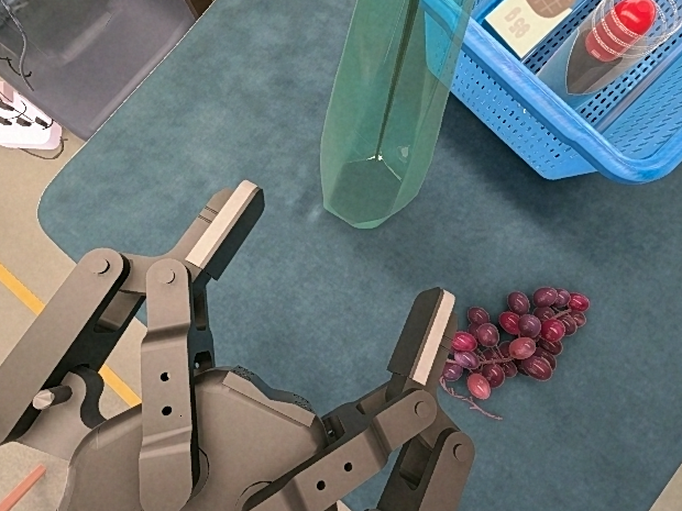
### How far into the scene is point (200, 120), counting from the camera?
approx. 328 mm

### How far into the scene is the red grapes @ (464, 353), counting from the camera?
approx. 259 mm

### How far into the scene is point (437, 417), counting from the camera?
approx. 99 mm

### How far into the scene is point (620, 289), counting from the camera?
approx. 293 mm

